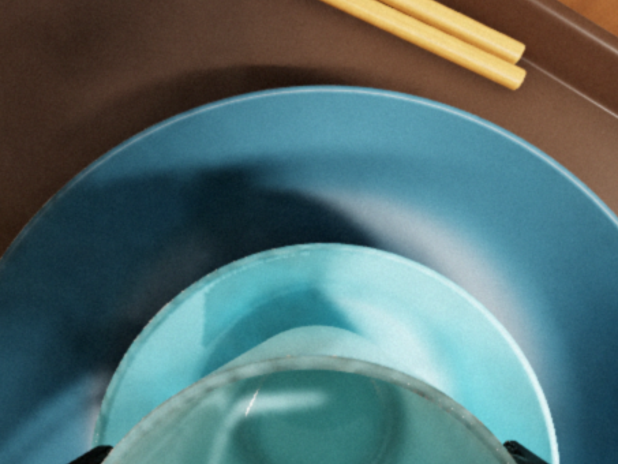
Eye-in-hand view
the depth at pixel x=560, y=315?
a) 25 millimetres b) 151 millimetres c) 45 millimetres d) 82 millimetres
b) 151 millimetres
What's nearer the camera in this picture, pixel x=179, y=321 or pixel x=2, y=79?
a) pixel x=2, y=79 b) pixel x=179, y=321
b) pixel x=179, y=321
Depth to pixel x=220, y=322, please.
a) 76 millimetres b) 638 millimetres c) 155 millimetres d) 314 millimetres
c) 155 millimetres
